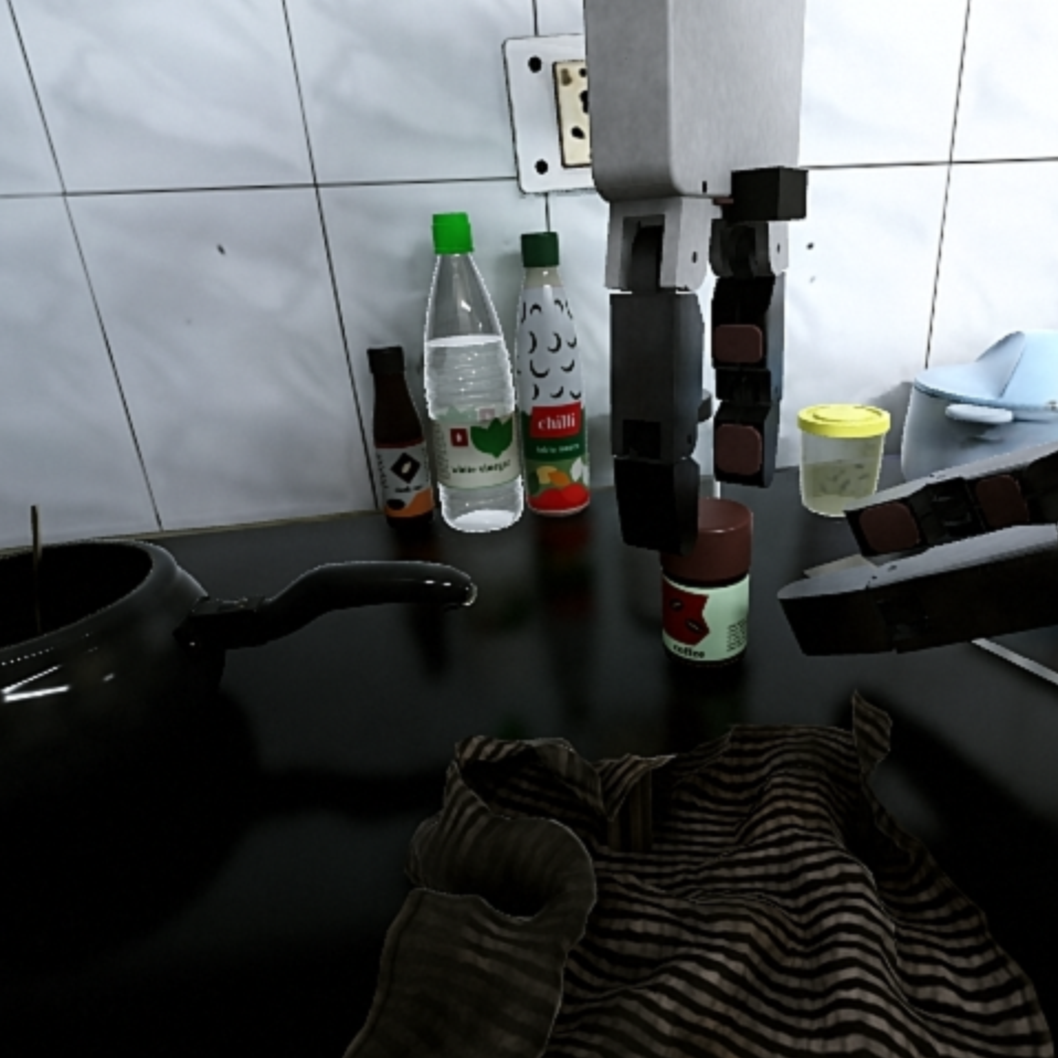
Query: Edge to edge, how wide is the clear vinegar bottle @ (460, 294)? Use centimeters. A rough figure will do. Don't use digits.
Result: Seven centimetres.
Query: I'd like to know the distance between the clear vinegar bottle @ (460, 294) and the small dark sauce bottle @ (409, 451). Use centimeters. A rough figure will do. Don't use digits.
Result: Fifteen centimetres.
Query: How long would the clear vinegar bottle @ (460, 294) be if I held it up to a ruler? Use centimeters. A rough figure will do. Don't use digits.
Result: Twenty-four centimetres.
